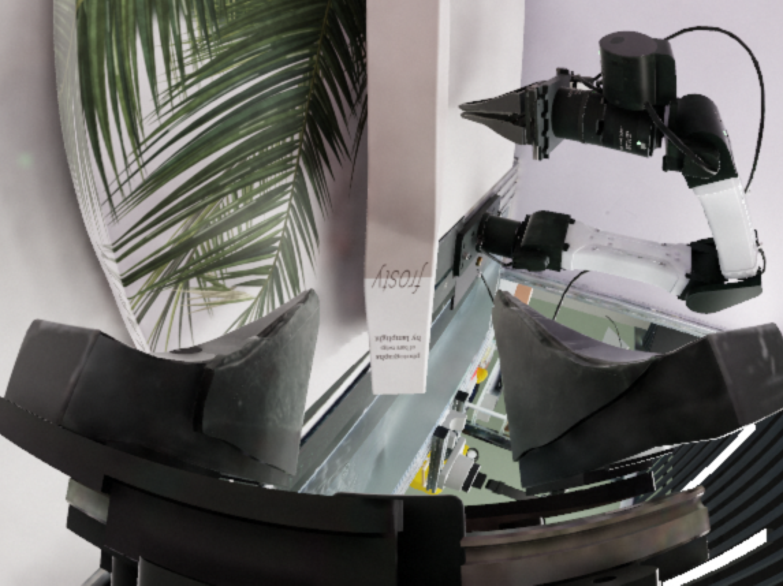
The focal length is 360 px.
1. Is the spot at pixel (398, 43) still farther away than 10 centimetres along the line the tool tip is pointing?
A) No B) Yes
A
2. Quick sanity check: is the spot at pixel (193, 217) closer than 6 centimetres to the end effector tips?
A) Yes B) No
B
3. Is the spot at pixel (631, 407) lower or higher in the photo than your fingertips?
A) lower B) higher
A
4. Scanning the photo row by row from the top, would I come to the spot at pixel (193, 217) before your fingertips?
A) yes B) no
A
